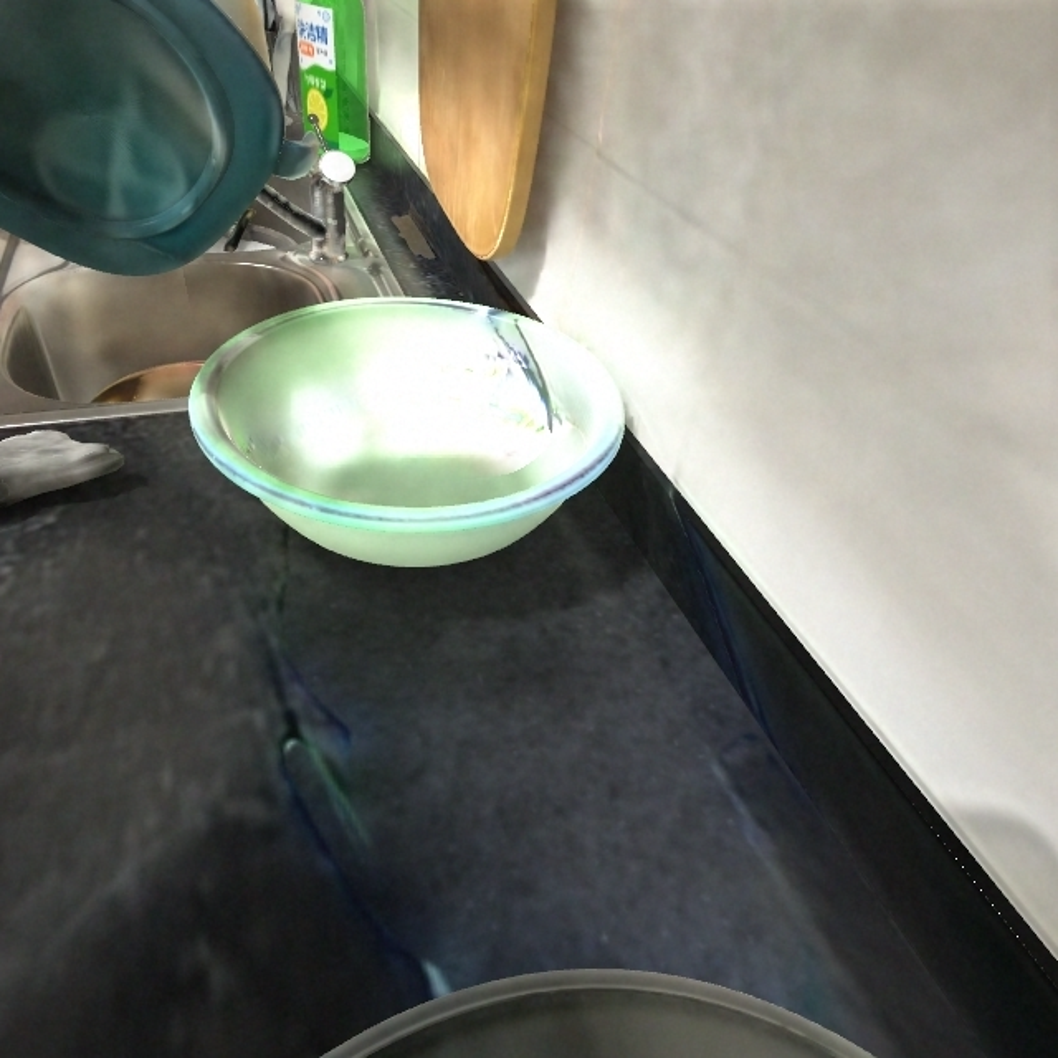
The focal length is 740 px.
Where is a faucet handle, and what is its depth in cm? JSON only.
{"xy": [339, 174], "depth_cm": 77.9}
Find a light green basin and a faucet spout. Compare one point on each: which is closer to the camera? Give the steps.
Light green basin: pixel (427, 481), depth: about 55.1 cm
Faucet spout: pixel (276, 200), depth: about 74.6 cm
Depths: 55.1 < 74.6
Closer: light green basin
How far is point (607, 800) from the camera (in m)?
0.377
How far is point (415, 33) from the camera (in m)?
0.849
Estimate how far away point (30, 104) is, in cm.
28.2
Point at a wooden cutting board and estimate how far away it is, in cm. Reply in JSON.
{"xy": [488, 181], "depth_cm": 60.1}
